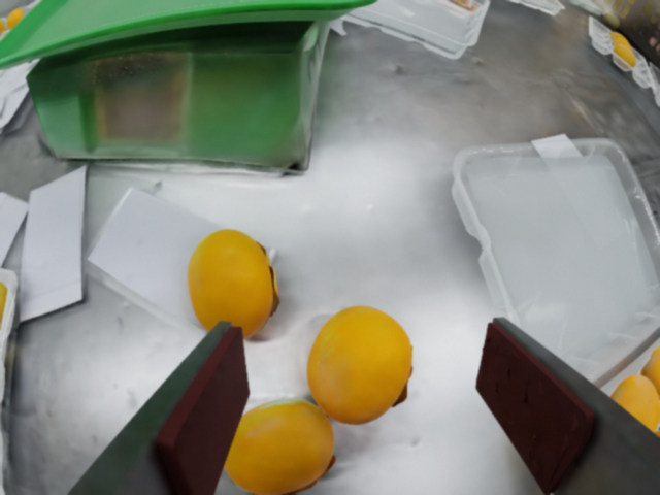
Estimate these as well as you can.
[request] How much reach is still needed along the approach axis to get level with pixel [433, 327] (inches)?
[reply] 3.8 in ahead.
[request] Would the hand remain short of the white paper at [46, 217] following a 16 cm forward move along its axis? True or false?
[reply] False
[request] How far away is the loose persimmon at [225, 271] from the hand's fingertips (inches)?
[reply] My estimate: 3.2 in.
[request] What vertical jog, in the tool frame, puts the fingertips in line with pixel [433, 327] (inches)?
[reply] Go 1.4 in down.
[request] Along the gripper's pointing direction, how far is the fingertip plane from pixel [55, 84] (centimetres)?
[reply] About 10.4 cm along the axis.
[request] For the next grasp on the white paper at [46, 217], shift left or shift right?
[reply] Left, as far as I can tell.
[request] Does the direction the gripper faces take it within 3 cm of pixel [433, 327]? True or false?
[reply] False
